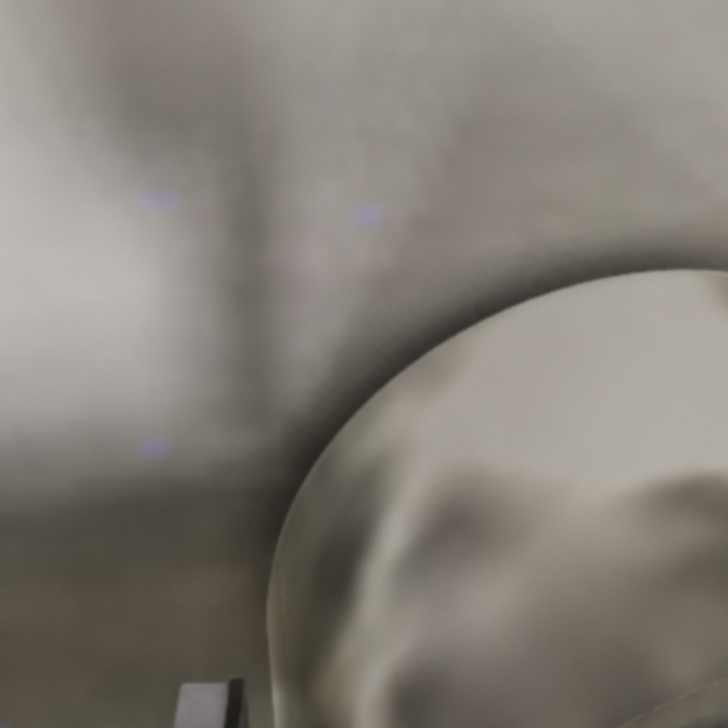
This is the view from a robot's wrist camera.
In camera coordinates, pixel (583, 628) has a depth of 9 centimeters.
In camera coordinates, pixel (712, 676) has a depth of 8 centimeters.
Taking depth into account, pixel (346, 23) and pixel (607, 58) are 3 centimeters apart.
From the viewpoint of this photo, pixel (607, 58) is 13 centimeters away.
